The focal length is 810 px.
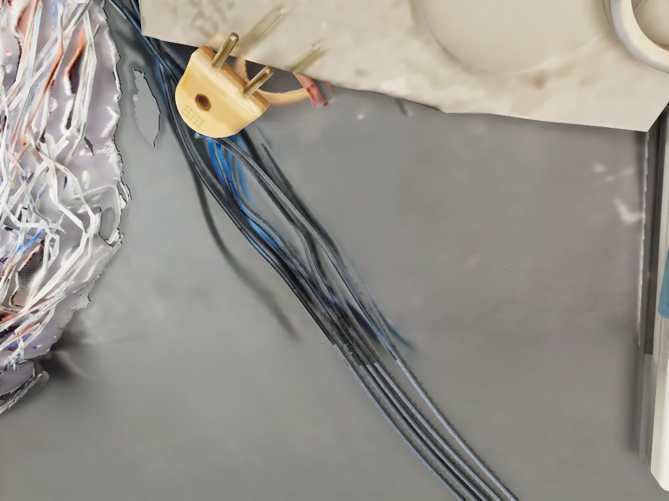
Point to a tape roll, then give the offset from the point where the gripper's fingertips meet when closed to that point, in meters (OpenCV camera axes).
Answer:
(620, 8), offset (0.100, -0.076, 0.168)

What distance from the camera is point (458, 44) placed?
1.022ft

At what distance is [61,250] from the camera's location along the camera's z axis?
0.40m

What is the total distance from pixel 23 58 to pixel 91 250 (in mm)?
102

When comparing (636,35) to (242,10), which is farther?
(242,10)

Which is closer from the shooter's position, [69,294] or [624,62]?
[624,62]

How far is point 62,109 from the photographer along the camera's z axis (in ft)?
1.19

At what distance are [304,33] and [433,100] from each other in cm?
5.8

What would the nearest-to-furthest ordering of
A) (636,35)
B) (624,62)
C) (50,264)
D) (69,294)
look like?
(636,35) → (624,62) → (50,264) → (69,294)

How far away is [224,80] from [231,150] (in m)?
0.05

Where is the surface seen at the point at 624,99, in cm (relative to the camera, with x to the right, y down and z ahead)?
(11.2, -5.8, 31.2)

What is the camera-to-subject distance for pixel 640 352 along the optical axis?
1.278ft

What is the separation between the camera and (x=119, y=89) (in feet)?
1.23

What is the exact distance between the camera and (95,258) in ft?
1.34

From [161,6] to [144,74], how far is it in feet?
0.16

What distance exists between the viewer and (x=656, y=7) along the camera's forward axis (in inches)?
11.66

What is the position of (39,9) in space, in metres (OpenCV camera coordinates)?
(-0.126, -0.103, 0.346)

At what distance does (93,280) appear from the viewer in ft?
1.38
